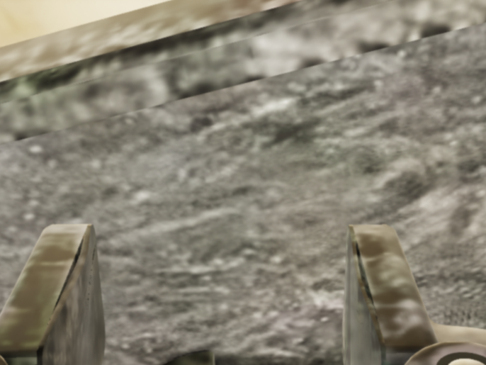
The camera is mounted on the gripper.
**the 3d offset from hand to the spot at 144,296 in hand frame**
2.9 cm left, then 7.1 cm down, then 12.9 cm forward

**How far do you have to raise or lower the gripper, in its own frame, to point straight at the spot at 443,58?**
1.1 cm up

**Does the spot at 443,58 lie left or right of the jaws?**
Right

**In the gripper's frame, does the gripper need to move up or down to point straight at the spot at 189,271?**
Down

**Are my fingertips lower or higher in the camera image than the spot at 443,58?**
Lower

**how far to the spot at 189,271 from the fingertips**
Roughly 14.0 cm

